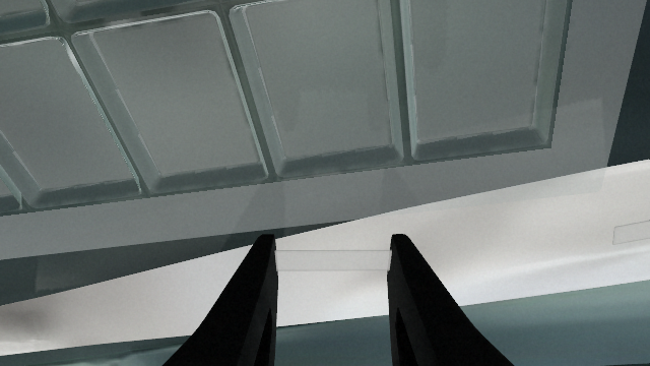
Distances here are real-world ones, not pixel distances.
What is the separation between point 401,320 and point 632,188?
6.4 cm

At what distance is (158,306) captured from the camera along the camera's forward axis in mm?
149

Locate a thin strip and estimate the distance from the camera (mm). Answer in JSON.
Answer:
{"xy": [311, 256], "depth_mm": 107}

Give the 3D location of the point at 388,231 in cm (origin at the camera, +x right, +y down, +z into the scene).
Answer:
(1.6, 1.2, 12.7)

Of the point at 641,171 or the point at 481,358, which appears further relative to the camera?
the point at 641,171

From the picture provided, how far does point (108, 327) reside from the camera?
6.15 inches

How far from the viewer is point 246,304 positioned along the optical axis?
8.1cm

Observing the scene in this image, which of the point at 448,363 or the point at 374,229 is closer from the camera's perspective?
the point at 448,363

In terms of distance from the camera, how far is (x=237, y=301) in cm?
8.1

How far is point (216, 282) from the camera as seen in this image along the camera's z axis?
0.141 metres

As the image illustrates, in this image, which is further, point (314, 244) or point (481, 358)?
point (314, 244)

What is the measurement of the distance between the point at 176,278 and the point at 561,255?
0.103m

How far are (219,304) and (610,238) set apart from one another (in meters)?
0.101

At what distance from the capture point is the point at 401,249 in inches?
3.87

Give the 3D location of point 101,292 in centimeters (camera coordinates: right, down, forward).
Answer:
(-6.4, 3.1, 14.5)

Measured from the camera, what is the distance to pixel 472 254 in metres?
0.133

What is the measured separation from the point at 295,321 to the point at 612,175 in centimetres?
9.4

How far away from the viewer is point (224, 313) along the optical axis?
78 mm
